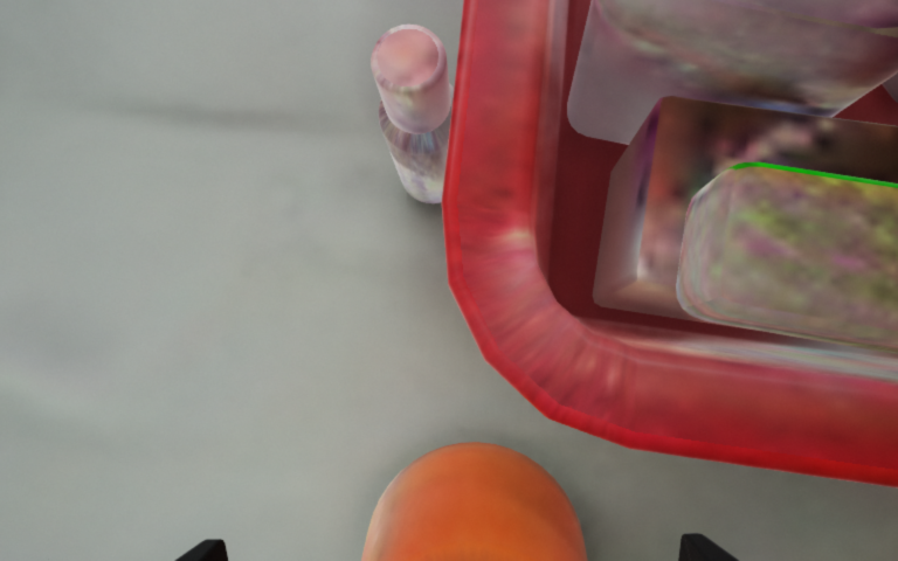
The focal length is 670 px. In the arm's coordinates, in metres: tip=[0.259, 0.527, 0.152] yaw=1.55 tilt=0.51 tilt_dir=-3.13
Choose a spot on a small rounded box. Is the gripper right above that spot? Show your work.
Small rounded box: at (786, 279)
Where the gripper would land: (464, 483)
Gap right in the picture ≈ 0.056 m
Gap up in the picture ≈ 0.045 m
Picture right, in the arm's axes = (cos(yaw), sin(yaw)) = (cos(1.55), sin(1.55)) = (0.021, 1.000)
Picture up, in the arm's axes = (-sin(yaw), cos(yaw)) = (-1.000, 0.021)
Move = gap right · picture right + gap up · picture up = 0.056 · (0.021, 1.000) + 0.045 · (-1.000, 0.021) = (-0.044, 0.057) m
New position = tip + move = (0.259, 0.527) + (-0.044, 0.057) = (0.215, 0.584) m
Length of the move = √((-0.044)² + 0.057²) = 0.072 m
Lined up (within 0.02 m)? 0.072 ≥ 0.02, so no
